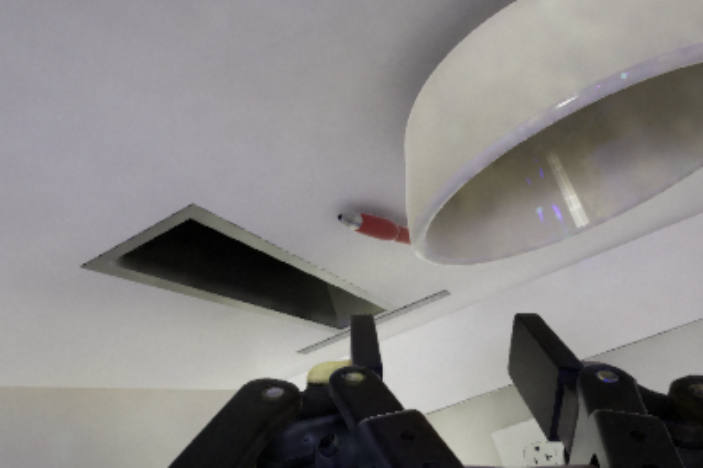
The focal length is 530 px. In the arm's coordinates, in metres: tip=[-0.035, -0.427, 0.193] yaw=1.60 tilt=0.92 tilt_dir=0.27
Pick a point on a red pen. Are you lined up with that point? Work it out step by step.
Red pen: at (365, 223)
Where the gripper would land, going straight down: (344, 89)
Error right in the picture ≈ 0.011 m
Error up in the picture ≈ -0.101 m
Picture right, in the arm's axes = (cos(yaw), sin(yaw)) = (cos(1.60), sin(1.60)) = (-0.029, 1.000)
Picture up, in the arm's axes = (-sin(yaw), cos(yaw)) = (-1.000, -0.029)
Move = error right × picture right + error up × picture up = 0.011 × (-0.029, 1.000) + (-0.101) × (-1.000, -0.029) = (0.101, 0.014) m
Target = tip + move = (-0.035, -0.427) + (0.101, 0.014) = (0.066, -0.413) m
Length of the move = √(0.101² + 0.014²) = 0.102 m
Lined up (within 0.02 m)? 0.102 ≥ 0.02, so no
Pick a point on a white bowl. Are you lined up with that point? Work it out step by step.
White bowl: at (577, 146)
Where the gripper would land, going straight down: (344, 89)
Error right in the picture ≈ 0.105 m
Error up in the picture ≈ -0.045 m
Picture right, in the arm's axes = (cos(yaw), sin(yaw)) = (cos(1.60), sin(1.60)) = (-0.029, 1.000)
Picture up, in the arm's axes = (-sin(yaw), cos(yaw)) = (-1.000, -0.029)
Move = error right × picture right + error up × picture up = 0.105 × (-0.029, 1.000) + (-0.045) × (-1.000, -0.029) = (0.042, 0.106) m
Target = tip + move = (-0.035, -0.427) + (0.042, 0.106) = (0.007, -0.321) m
Length of the move = √(0.042² + 0.106²) = 0.114 m
Lined up (within 0.02 m)? 0.114 ≥ 0.02, so no
